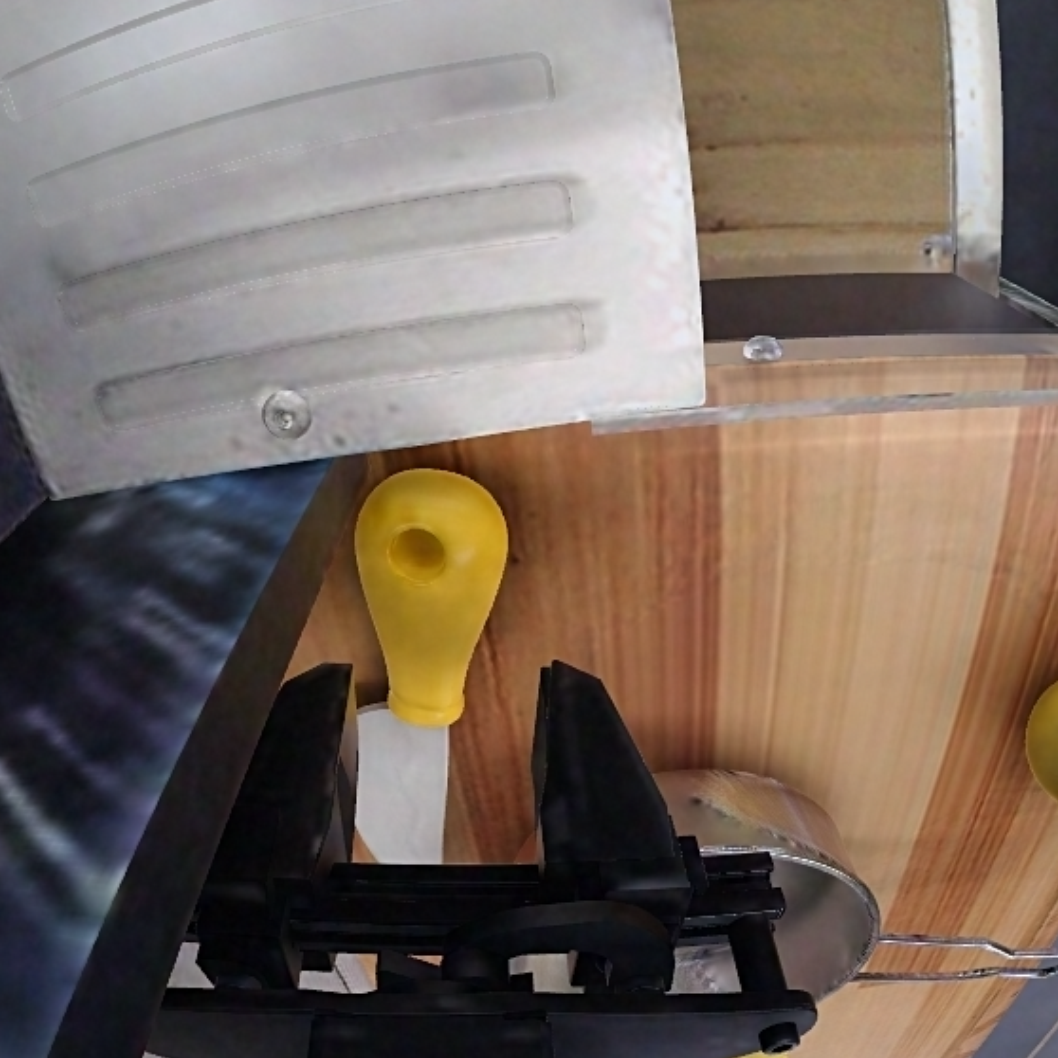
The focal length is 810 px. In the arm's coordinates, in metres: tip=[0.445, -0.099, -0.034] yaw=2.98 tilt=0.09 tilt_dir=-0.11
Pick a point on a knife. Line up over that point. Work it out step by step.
Knife: at (435, 600)
Spot straight below the gripper: (450, 667)
Error right in the picture ≈ -0.002 m
Error up in the picture ≈ 0.018 m
Picture right, in the arm's axes = (cos(yaw), sin(yaw)) = (cos(2.98), sin(2.98)) = (-0.987, 0.161)
Picture up, in the arm's axes = (-sin(yaw), cos(yaw)) = (-0.161, -0.987)
Move = error right × picture right + error up × picture up = -0.002 × (-0.987, 0.161) + 0.018 × (-0.161, -0.987) = (-0.001, -0.018) m
New position = tip + move = (0.445, -0.099) + (-0.001, -0.018) = (0.444, -0.117) m
Distance to move = √((-0.001)² + (-0.018)²) = 0.018 m
Lined up already (within 0.02 m)? 0.018 < 0.02, so yes
